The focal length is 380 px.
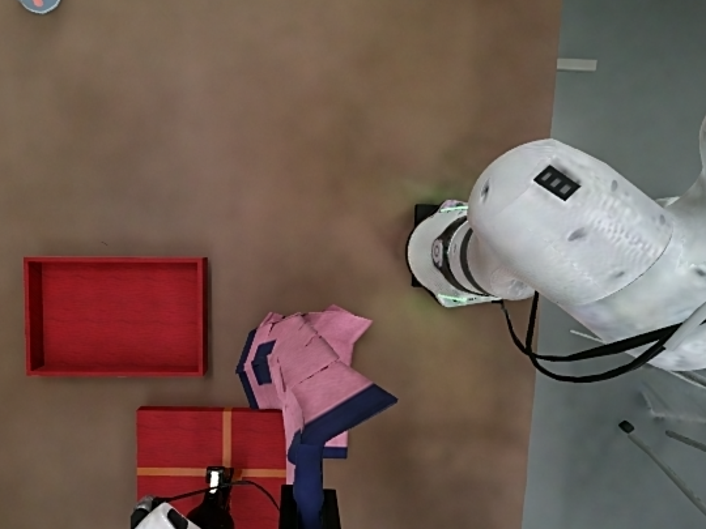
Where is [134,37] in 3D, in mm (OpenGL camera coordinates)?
(-395, 409, -626)

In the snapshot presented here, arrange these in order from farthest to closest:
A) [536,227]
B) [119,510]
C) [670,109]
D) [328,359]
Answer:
[670,109] → [119,510] → [536,227] → [328,359]

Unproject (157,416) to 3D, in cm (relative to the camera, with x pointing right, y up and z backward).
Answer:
(-34.9, -26.9, -62.2)

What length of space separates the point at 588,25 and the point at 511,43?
3.569ft

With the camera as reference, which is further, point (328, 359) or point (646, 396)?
point (646, 396)

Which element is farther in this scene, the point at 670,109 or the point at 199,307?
the point at 670,109

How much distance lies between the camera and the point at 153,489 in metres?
0.62

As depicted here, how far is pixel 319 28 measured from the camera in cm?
67.7

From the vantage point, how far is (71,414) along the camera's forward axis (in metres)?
0.63

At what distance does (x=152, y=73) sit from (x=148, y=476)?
0.72m

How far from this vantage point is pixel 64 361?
621mm

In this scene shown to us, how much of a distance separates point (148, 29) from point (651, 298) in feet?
2.63

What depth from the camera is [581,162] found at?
0.32 m

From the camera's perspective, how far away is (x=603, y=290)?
1.080 feet

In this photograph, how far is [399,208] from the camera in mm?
711

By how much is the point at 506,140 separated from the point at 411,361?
0.44 m

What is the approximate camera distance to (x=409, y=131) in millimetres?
710
